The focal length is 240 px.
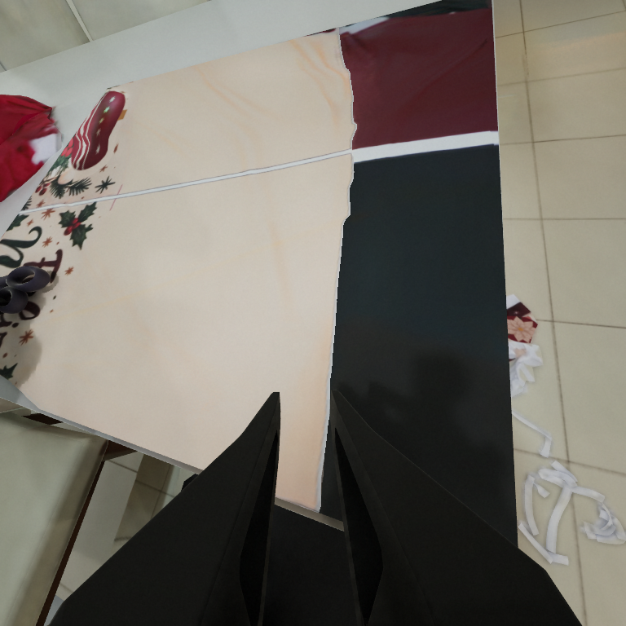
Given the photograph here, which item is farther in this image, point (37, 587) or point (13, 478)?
point (13, 478)

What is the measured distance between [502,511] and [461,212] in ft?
0.754

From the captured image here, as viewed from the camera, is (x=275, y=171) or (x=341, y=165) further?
(x=275, y=171)

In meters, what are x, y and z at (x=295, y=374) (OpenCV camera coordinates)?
(-0.015, 0.054, 0.211)

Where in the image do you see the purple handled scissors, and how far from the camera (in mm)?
(17, 293), 330 mm

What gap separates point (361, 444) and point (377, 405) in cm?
13.3

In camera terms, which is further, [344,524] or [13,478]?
[13,478]

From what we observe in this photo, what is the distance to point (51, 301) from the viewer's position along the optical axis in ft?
1.104

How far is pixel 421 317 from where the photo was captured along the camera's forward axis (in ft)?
0.662

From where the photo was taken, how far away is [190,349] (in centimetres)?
24.9

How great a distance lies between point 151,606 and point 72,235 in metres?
0.529

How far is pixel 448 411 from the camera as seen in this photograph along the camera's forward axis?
174 millimetres

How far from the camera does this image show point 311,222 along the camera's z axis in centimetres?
26.7

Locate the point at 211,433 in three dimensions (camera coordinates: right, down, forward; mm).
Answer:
(-89, 105, 212)

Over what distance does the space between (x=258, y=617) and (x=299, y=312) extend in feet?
0.611

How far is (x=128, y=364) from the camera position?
0.861 feet

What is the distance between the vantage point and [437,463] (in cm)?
16.5

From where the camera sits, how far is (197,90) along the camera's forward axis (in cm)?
44.9

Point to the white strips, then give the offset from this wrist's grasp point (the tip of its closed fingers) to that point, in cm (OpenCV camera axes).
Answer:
(609,526), offset (79.6, 53.3, 54.2)
